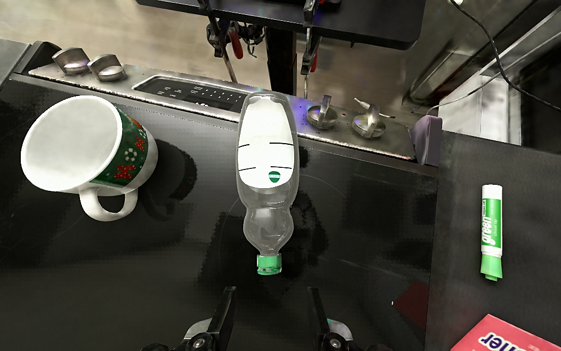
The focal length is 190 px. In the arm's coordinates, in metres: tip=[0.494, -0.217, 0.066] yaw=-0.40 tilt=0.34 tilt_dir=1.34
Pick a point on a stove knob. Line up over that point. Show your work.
Stove knob: pixel (323, 111)
Spot straight below the gripper: (279, 268)
Error right in the picture ≈ 0.067 m
Error up in the picture ≈ 0.217 m
Picture right, in the arm's axes = (cos(yaw), sin(yaw)) = (cos(-0.40), sin(-0.40)) = (0.921, -0.389)
Picture up, in the arm's axes = (-sin(yaw), cos(yaw)) = (0.389, 0.921)
Move = error right × picture right + error up × picture up = 0.067 × (0.921, -0.389) + 0.217 × (0.389, 0.921) = (0.146, 0.174) m
New position = tip + move = (0.494, -0.217) + (0.146, 0.174) = (0.640, -0.043) m
Length of the move = √(0.146² + 0.174²) = 0.227 m
Lined up to begin with (within 0.02 m)? 0.227 ≥ 0.02, so no
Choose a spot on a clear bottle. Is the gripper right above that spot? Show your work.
Clear bottle: pixel (268, 184)
Spot straight below the gripper: (279, 268)
Error right in the picture ≈ -0.012 m
Error up in the picture ≈ 0.098 m
Picture right, in the arm's axes = (cos(yaw), sin(yaw)) = (cos(-0.40), sin(-0.40)) = (0.921, -0.389)
Picture up, in the arm's axes = (-sin(yaw), cos(yaw)) = (0.389, 0.921)
Move = error right × picture right + error up × picture up = -0.012 × (0.921, -0.389) + 0.098 × (0.389, 0.921) = (0.027, 0.095) m
New position = tip + move = (0.494, -0.217) + (0.027, 0.095) = (0.521, -0.122) m
Length of the move = √(0.027² + 0.095²) = 0.099 m
Lined up (within 0.02 m)? 0.099 ≥ 0.02, so no
